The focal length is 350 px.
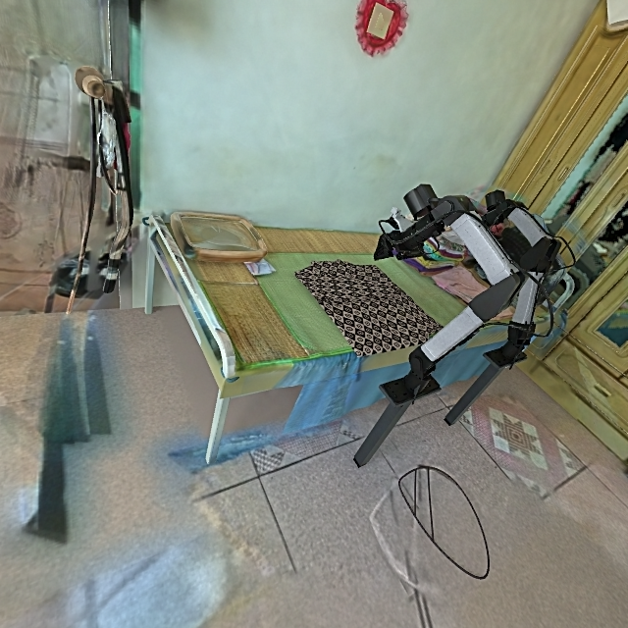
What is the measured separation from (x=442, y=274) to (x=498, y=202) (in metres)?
0.49

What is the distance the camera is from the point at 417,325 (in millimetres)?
1413

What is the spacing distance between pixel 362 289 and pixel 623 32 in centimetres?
174.3

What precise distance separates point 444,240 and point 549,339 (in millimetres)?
923

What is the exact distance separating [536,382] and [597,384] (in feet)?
1.03

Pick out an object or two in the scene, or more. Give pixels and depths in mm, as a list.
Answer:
- yellow wardrobe drawer (591, 378): 1899 mm
- brown framed panel (215, 235): 1408 mm
- red frilled wall ornament (385, 17): 1334 mm

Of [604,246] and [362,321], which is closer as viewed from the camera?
[362,321]

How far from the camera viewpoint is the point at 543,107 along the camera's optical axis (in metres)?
1.97

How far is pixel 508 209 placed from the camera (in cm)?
138.5

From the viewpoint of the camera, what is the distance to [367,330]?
4.216 ft

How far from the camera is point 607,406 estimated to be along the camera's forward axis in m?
1.85

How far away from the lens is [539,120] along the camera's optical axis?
1.98 meters

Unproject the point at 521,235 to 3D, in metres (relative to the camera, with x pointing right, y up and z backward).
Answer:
(1.100, 0.419, -1.877)

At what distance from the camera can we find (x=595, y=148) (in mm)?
1781

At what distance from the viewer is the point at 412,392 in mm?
1072

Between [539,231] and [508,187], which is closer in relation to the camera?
[539,231]

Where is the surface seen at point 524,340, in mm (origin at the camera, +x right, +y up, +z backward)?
(794, -102, -1337)
